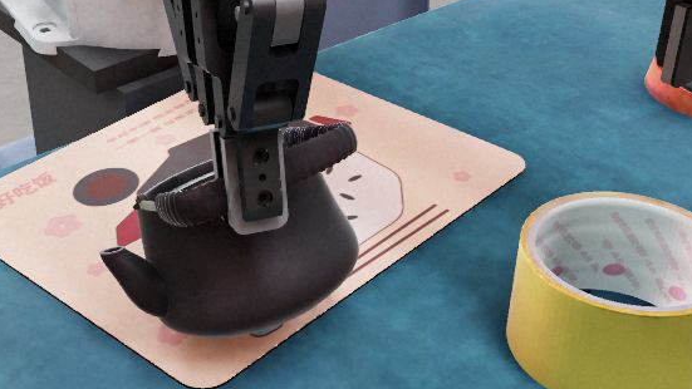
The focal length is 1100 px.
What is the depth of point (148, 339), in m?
0.498
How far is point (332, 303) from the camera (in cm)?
51.8
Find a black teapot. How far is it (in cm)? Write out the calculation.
Pixel: (273, 286)
Edge pixels: (124, 291), (337, 204)
Size in pixels = √((337 - 124)² + (291 - 204)²) = 230 px
Physical size ≈ 9.8 cm
Depth = focal length · physical size / size in pixels = 1100 · 9.8 / 230 = 46.9 cm
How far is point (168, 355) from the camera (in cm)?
48.9
